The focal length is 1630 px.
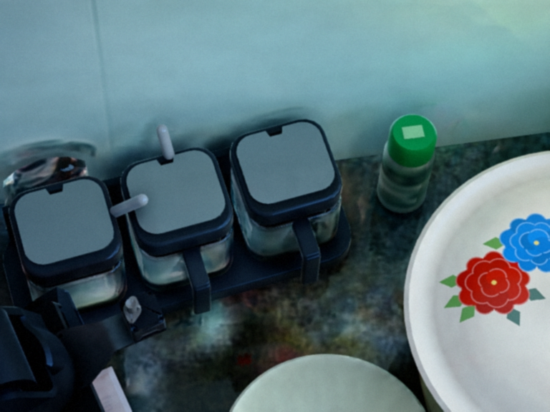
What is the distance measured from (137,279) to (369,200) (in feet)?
0.685

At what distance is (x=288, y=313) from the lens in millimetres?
1320

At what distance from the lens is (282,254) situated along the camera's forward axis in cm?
131.4

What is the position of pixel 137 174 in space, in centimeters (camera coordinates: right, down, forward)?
(-10.6, -2.4, 126.2)

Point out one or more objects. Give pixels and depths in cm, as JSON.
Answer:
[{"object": "green capped bottle", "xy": [405, 191], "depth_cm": 132.5}, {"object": "spice box", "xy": [297, 165], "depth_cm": 127.0}]

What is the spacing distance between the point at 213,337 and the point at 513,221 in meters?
0.269

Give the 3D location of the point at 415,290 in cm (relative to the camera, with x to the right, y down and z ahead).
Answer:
(10.2, 6.1, 118.1)

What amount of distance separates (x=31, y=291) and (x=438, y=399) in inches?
13.03

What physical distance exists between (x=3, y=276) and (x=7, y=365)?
255 mm

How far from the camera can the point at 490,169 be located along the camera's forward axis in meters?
1.228

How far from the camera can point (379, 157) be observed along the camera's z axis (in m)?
1.388

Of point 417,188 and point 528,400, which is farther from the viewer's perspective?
point 417,188

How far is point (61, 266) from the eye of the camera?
122.8cm

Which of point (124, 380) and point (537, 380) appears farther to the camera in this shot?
point (124, 380)

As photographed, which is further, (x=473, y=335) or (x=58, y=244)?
(x=58, y=244)

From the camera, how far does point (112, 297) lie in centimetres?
128.6

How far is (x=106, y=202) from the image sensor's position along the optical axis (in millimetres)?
1253

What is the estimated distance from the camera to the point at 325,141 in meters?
1.284
